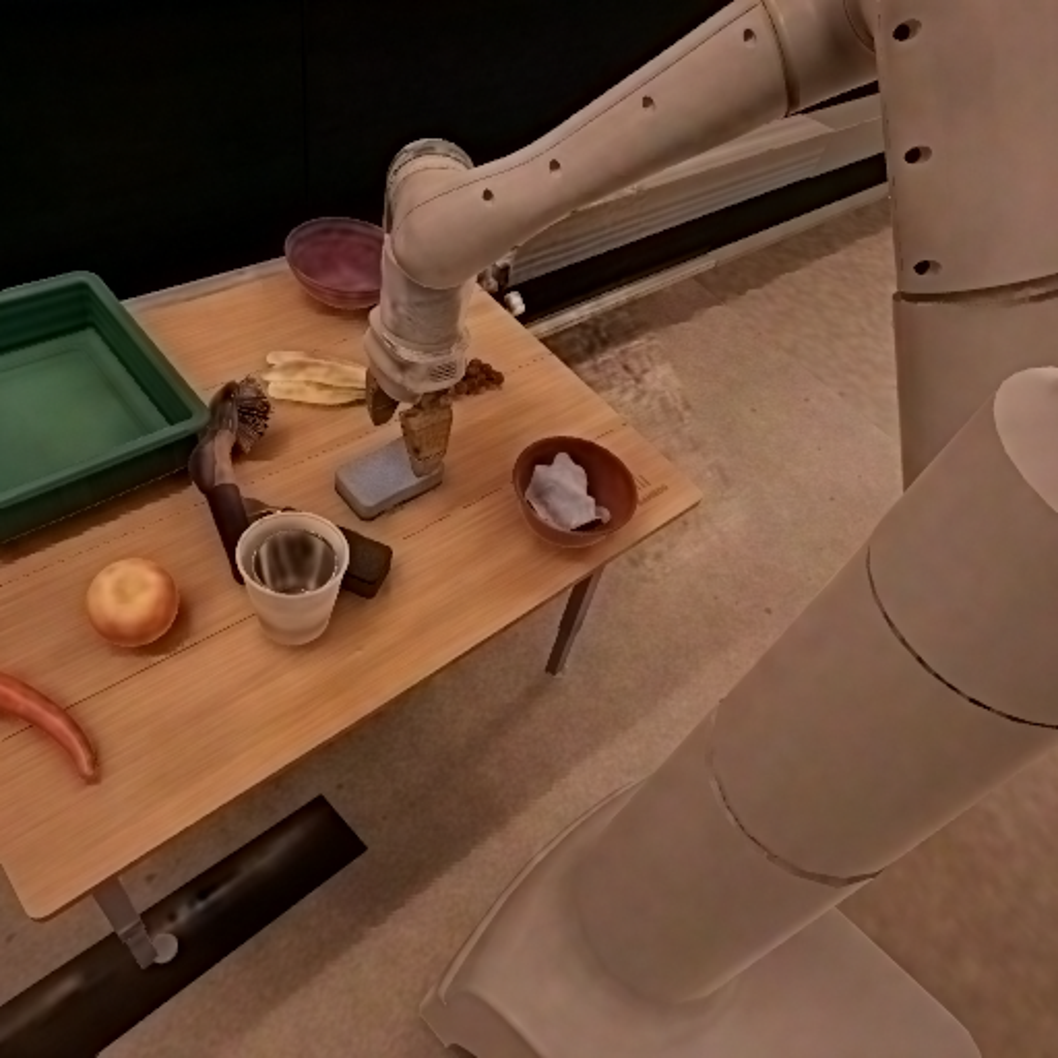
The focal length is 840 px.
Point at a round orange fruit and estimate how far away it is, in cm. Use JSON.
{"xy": [151, 596], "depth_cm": 73.0}
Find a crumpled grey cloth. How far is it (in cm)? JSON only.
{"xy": [573, 507], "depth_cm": 89.9}
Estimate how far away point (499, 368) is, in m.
1.102
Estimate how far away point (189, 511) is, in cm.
86.4
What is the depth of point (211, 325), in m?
1.034
